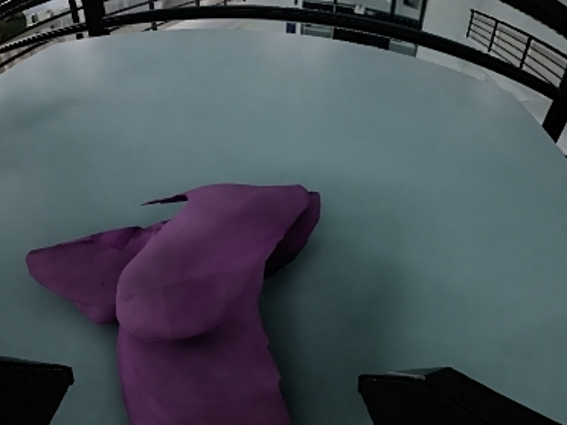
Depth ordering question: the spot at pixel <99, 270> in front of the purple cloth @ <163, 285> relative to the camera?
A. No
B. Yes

A.

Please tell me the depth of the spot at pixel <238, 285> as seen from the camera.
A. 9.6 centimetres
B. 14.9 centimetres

A.

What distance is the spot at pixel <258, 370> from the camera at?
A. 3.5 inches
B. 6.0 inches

A.

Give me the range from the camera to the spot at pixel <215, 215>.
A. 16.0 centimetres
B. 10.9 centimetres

B.

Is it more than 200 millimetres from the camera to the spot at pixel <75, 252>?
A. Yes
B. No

B.

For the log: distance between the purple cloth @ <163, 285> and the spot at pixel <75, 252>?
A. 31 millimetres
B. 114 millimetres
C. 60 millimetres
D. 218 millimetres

C.

